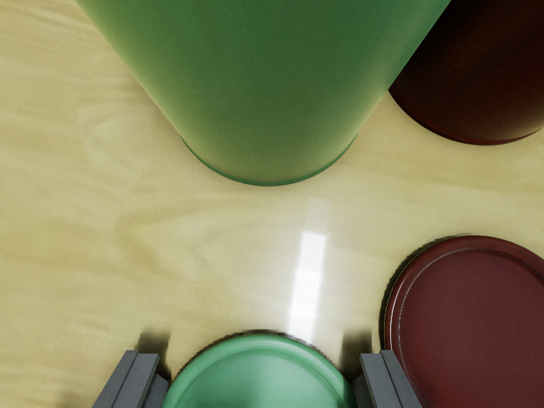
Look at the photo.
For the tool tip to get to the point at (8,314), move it 11.3 cm to the left, 0.7 cm up and 0.8 cm forward.
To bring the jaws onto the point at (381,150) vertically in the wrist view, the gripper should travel 6.8 cm up.
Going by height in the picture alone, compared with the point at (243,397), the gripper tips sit higher.
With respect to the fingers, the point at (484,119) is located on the right.
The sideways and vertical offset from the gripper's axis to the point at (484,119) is 9.6 cm to the right and 8.5 cm up.
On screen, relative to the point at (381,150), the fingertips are lower.
